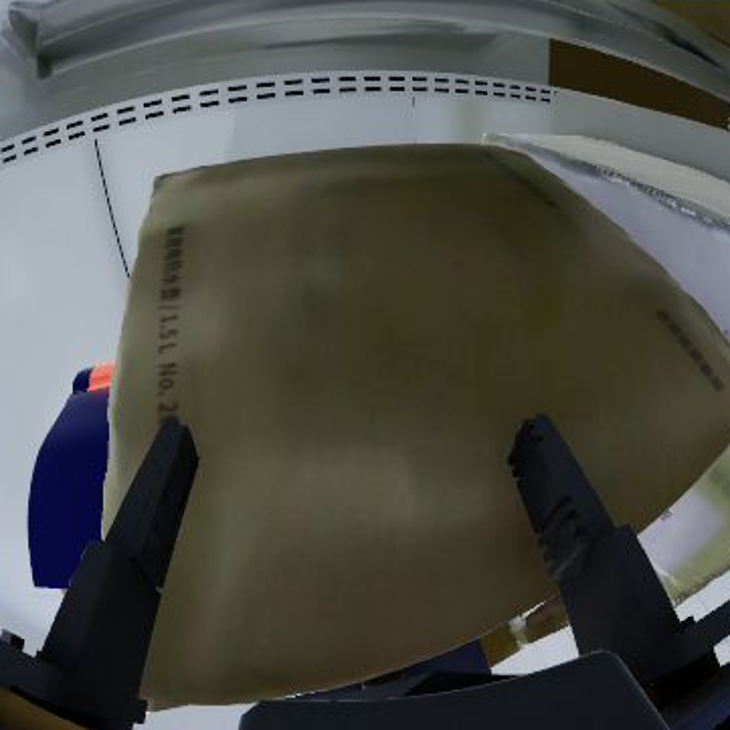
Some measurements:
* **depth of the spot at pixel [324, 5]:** 246 mm.
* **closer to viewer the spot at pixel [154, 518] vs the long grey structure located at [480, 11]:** The spot at pixel [154, 518].
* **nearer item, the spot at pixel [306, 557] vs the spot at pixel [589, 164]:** The spot at pixel [306, 557].
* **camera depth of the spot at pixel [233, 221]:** 164 mm.
